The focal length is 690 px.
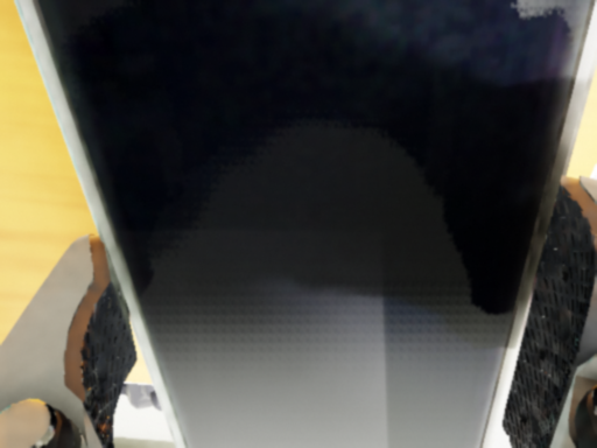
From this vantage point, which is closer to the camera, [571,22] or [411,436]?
[571,22]

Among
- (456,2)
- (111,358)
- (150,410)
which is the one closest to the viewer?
(456,2)

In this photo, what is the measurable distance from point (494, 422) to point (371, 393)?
0.105 ft

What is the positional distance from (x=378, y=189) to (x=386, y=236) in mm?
11

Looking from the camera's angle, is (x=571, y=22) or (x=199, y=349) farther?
(x=199, y=349)

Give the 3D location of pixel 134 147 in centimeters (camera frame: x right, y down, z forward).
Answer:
(-2.5, -1.2, 10.4)

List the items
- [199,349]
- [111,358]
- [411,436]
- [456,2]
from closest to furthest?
[456,2] < [111,358] < [199,349] < [411,436]

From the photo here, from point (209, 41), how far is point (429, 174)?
40mm

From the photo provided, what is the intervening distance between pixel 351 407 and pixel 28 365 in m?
0.079

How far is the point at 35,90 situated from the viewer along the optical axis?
0.743 ft

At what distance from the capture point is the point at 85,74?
9.5 cm

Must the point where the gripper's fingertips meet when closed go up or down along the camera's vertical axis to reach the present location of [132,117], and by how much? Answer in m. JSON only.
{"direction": "up", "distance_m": 0.017}

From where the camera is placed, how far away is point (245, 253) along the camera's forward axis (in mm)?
120

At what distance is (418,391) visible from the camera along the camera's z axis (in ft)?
0.498

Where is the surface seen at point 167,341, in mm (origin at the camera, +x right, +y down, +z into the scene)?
(-26, 24, 138)

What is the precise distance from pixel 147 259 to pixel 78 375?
1.12 inches

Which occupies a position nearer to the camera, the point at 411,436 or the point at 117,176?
the point at 117,176

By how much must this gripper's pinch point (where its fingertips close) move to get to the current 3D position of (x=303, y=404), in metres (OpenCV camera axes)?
(-0.004, 0.039, 0.023)

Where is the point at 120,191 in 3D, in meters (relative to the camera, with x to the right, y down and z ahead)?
(-0.029, -0.005, 0.110)

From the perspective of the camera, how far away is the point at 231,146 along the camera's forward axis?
4.11 inches

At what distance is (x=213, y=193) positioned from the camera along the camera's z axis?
0.111 meters

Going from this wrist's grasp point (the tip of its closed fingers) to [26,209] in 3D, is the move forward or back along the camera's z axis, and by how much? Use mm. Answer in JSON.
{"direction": "forward", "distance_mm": 131}

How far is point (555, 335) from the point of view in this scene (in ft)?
0.334

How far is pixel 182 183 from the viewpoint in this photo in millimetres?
109

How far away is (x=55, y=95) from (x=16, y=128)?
0.155 metres

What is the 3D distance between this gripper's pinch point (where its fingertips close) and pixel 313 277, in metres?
0.010

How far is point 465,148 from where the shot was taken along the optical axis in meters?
0.105
